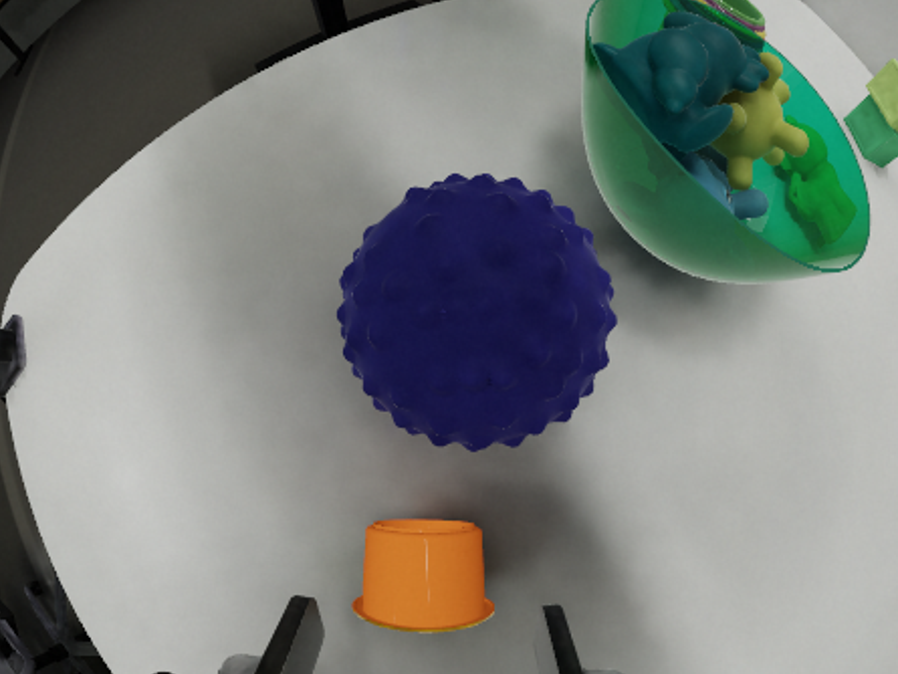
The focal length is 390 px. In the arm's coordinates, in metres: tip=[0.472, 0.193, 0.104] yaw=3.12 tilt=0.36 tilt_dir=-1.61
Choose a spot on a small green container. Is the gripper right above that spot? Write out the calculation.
Small green container: pixel (747, 13)
Where the gripper would land: (429, 571)
Gap right in the image ≈ 0.221 m
Gap up in the image ≈ 0.326 m
Image right, in the arm's axes = (cos(yaw), sin(yaw)) = (cos(3.12), sin(3.12)) = (-1.000, 0.022)
Image up, in the arm's axes = (-sin(yaw), cos(yaw)) = (-0.022, -1.000)
Move = gap right × image right + gap up × image up = 0.221 × (-1.000, 0.022) + 0.326 × (-0.022, -1.000) = (-0.228, -0.321) m
Goal = tip + move = (0.472, 0.193) + (-0.228, -0.321) = (0.244, -0.128) m
Distance to move = √((-0.228)² + (-0.321)²) = 0.394 m
Lined up (within 0.02 m)? 0.394 ≥ 0.02, so no
